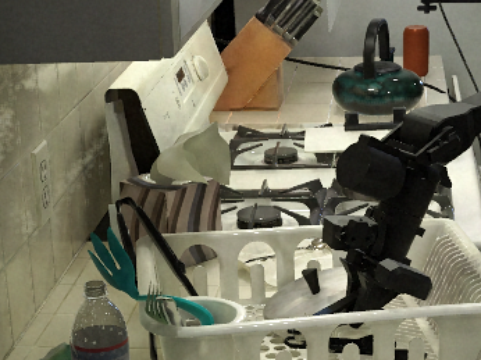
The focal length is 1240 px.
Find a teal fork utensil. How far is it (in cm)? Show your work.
Position in the image: (127, 282)
Edge pixels: (94, 233), (137, 301)
Span in pixels = √((137 - 94)² + (301 - 233)²) = 80 px
Physical span ≈ 9.5 cm
Distance = focal length × physical span / span in pixels = 1240 × 9.5 / 80 = 147.2 cm
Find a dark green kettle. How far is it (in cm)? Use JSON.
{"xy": [348, 95], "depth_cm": 274.2}
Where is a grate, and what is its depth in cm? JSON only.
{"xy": [314, 202], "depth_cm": 216.8}
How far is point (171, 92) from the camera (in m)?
2.18
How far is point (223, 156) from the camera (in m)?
1.83
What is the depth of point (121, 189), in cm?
192.5
